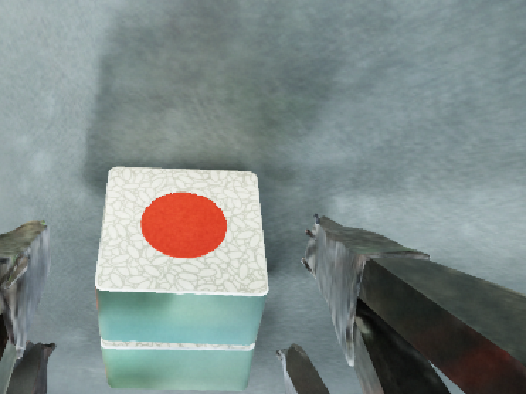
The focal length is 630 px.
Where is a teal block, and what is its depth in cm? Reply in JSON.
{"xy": [199, 237], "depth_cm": 14.0}
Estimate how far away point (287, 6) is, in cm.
12.3
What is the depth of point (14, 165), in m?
0.16
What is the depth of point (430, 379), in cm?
11.5
